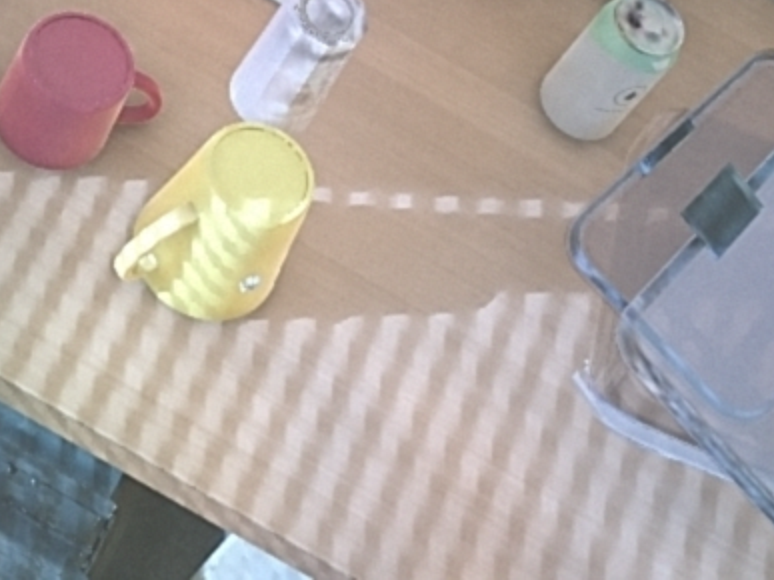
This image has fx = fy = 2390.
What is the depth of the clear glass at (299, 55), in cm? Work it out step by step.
Real size ≈ 6.4 cm
Edges: (262, 32), (335, 78)
Size in the image = √((335 − 262)² + (78 − 32)²) = 86 px
Distance from the camera = focal length × real size / size in the image = 2390 × 6.4 / 86 = 177.9 cm
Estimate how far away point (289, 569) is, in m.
1.624
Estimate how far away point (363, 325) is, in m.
1.673
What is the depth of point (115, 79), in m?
1.626
